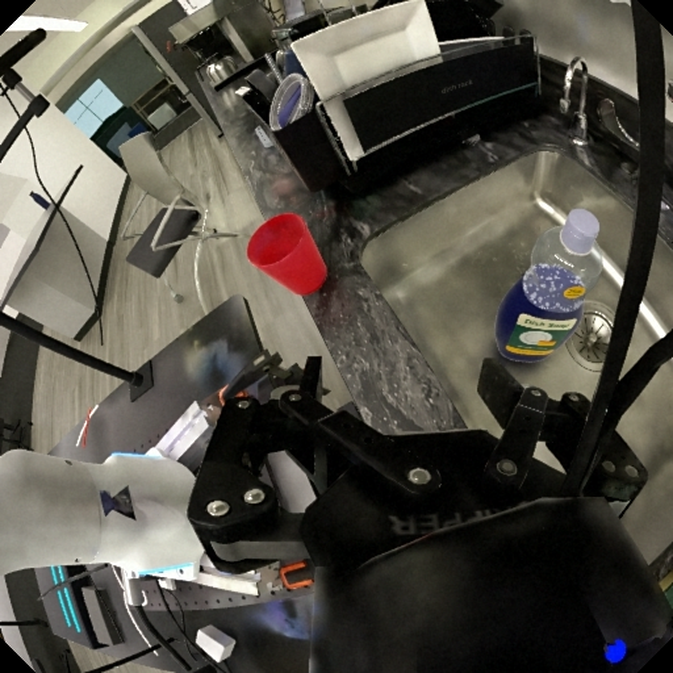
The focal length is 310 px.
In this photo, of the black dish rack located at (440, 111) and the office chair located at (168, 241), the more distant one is the office chair.
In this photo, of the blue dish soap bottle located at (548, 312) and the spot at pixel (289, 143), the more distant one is the spot at pixel (289, 143).
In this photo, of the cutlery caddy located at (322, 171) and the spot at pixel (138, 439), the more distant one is the spot at pixel (138, 439).
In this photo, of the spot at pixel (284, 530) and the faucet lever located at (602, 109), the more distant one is the faucet lever located at (602, 109).
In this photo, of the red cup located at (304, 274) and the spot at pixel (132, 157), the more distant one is the spot at pixel (132, 157).
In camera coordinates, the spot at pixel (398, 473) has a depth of 71 mm.
